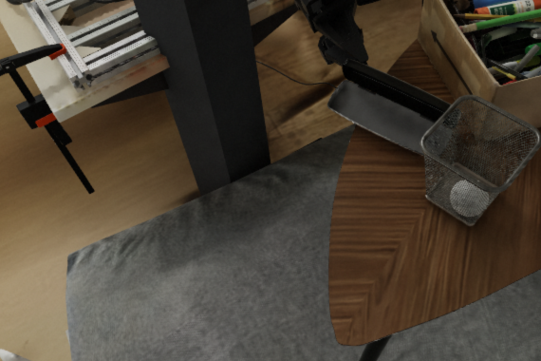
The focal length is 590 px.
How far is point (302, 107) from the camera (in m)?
2.02
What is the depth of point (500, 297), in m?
1.10
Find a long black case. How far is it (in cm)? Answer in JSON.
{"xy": [412, 117], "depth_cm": 75.7}
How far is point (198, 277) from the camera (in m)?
1.17
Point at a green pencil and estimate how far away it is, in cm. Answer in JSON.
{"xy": [507, 21], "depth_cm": 74.2}
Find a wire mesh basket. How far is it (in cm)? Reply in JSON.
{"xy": [442, 200], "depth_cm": 66.8}
